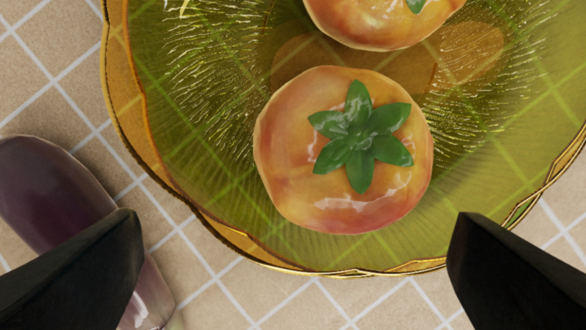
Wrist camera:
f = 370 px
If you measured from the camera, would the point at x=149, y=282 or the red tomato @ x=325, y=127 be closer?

the red tomato @ x=325, y=127

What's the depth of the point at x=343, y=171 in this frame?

approximately 15.3 cm

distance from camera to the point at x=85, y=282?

approximately 9.2 cm

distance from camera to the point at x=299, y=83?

approximately 15.5 cm

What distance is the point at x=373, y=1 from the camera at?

approximately 15.5 cm

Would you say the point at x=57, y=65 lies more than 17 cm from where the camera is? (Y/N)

Y

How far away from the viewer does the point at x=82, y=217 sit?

approximately 19.4 cm

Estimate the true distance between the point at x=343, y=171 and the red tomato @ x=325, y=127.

approximately 2.0 cm

